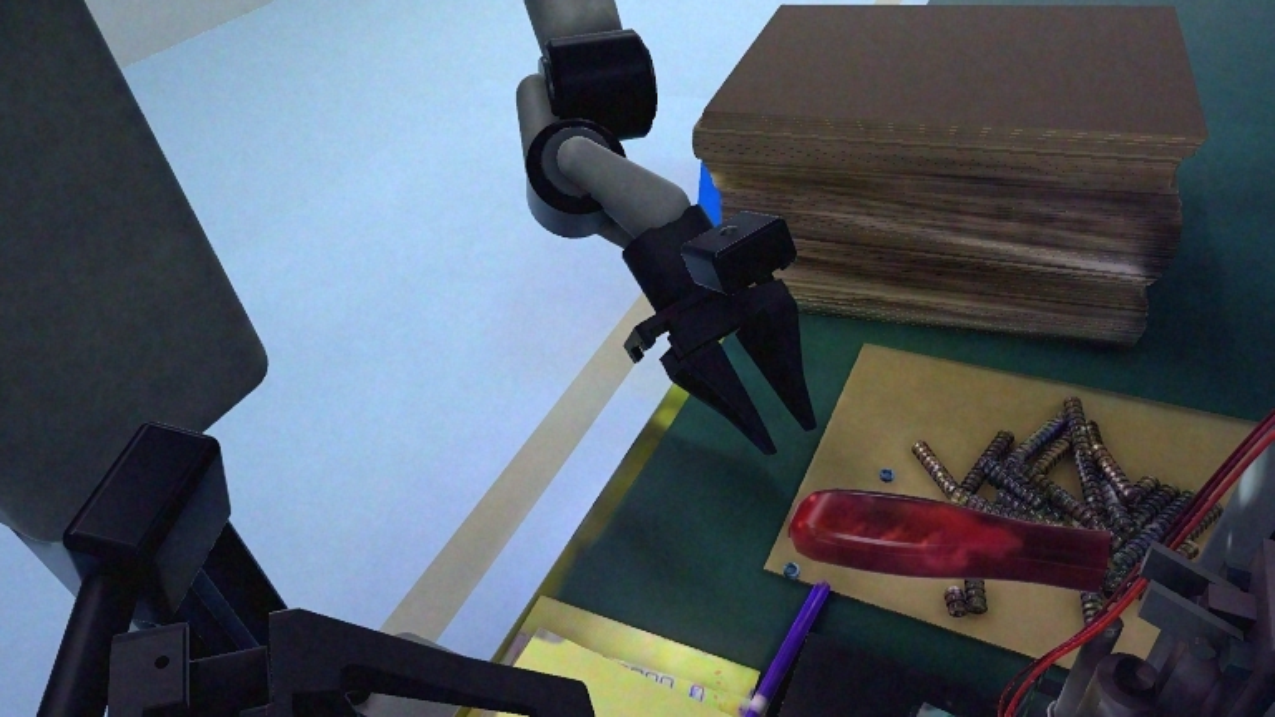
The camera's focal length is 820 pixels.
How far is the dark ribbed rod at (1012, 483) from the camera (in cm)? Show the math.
True span ≈ 4.8 cm
Edges: (981, 459), (1042, 505)
Span in the image = √((1042 − 981)² + (505 − 459)²) = 76 px
Depth = focal length × true span / span in the image = 820 × 4.8 / 76 = 51.8 cm
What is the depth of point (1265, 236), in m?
0.757
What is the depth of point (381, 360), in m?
2.058
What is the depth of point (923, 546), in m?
0.225
